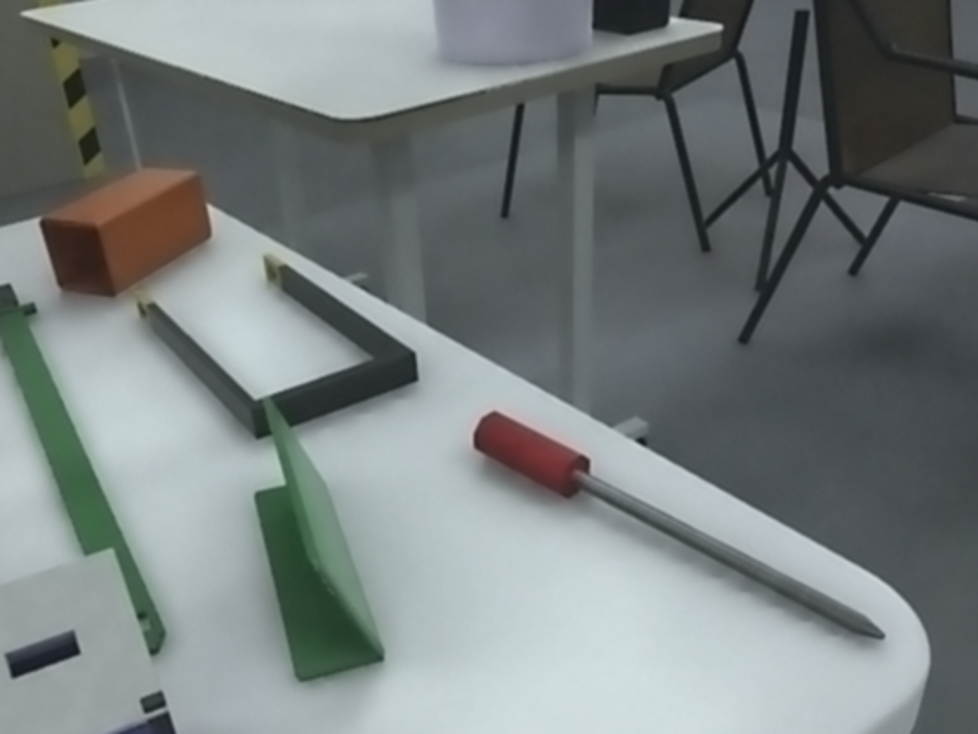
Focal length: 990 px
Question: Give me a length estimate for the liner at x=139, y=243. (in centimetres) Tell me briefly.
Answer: 9.7cm end to end.

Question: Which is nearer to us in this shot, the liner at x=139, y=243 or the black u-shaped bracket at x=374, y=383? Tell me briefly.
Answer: the black u-shaped bracket

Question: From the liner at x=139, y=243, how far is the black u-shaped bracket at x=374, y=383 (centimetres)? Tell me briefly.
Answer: Just about 20.1cm.

